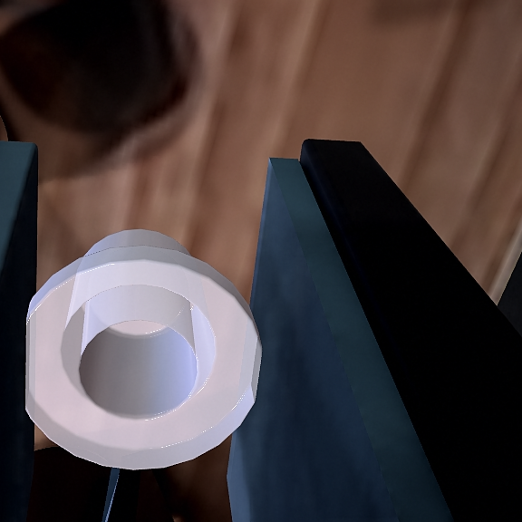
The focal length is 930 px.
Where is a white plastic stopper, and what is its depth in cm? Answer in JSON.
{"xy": [150, 366], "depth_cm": 7.1}
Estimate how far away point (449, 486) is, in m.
0.034
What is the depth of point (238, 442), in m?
0.071
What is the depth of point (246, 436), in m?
0.068
